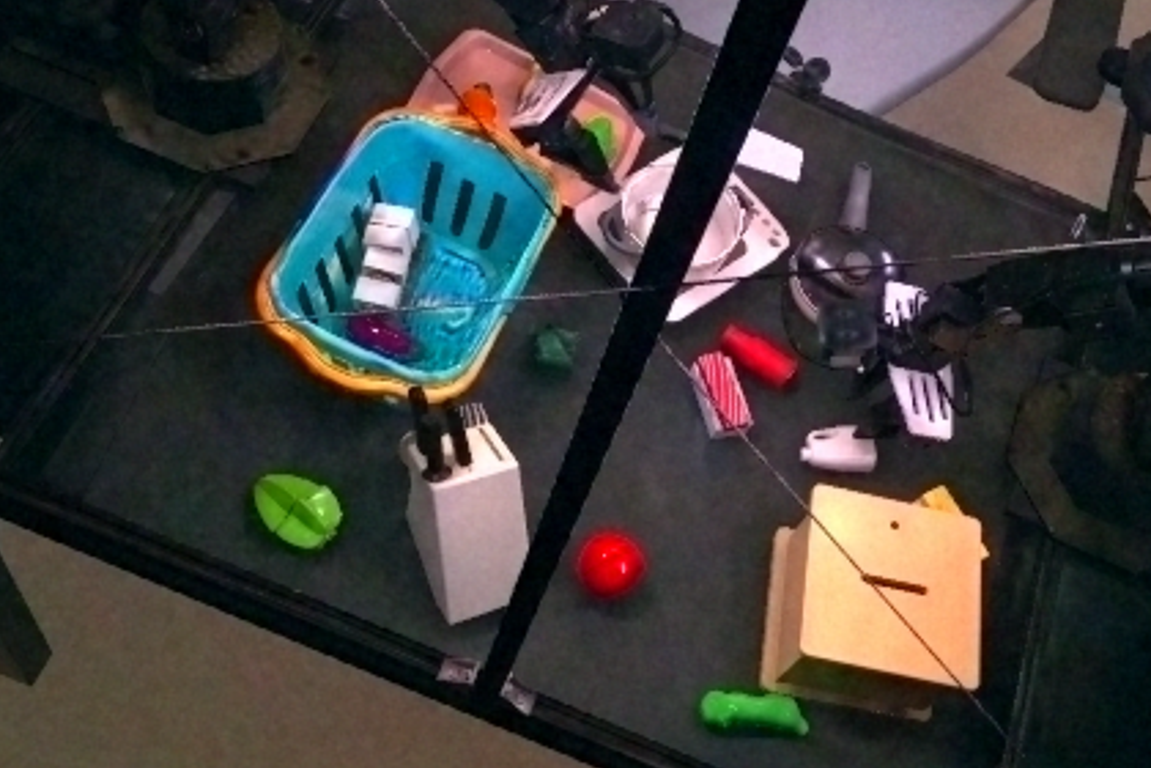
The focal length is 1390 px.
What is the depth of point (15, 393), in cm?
117.1
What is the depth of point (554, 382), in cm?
128.5
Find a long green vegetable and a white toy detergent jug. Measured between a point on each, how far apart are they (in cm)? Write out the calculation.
Long green vegetable: pixel (738, 711), depth ≈ 114.0 cm
White toy detergent jug: pixel (839, 448), depth ≈ 128.5 cm
Offset in the image plane ≈ 22.8 cm
Depth offset = 128.5 − 114.0 = 14.5 cm
Distance = √(offset in the image plane² + depth offset²) = √(22.8² + 14.5²) = 27.0 cm
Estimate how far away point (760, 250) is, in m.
1.367
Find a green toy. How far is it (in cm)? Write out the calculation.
Pixel: (313, 506)
Edges: (255, 497), (336, 524)
Apparent size = √((336 − 255)² + (524 − 497)²) = 85 px
True size ≈ 7.1 cm
Depth = focal length × true size / apparent size = 1390 × 7.1 / 85 = 116.1 cm
